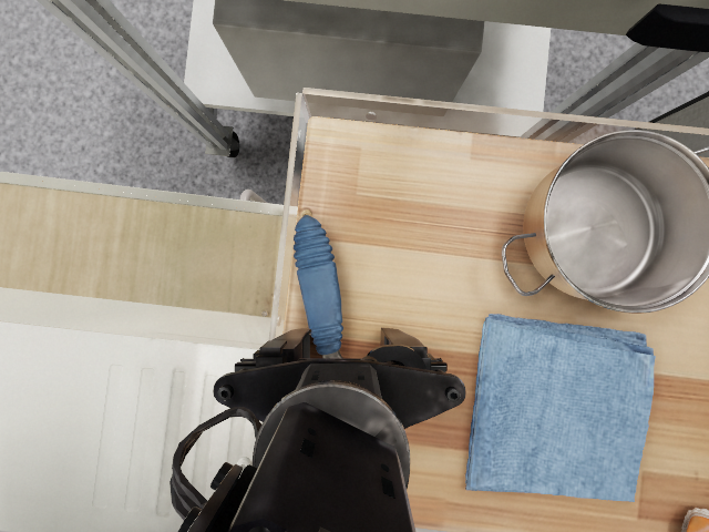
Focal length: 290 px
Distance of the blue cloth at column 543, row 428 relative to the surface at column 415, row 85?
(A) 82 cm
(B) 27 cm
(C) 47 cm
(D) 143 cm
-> (C) 47 cm
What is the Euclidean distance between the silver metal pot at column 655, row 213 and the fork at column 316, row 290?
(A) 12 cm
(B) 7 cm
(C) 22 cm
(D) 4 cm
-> (C) 22 cm
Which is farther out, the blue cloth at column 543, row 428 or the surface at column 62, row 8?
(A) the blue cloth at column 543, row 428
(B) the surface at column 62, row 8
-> (B) the surface at column 62, row 8
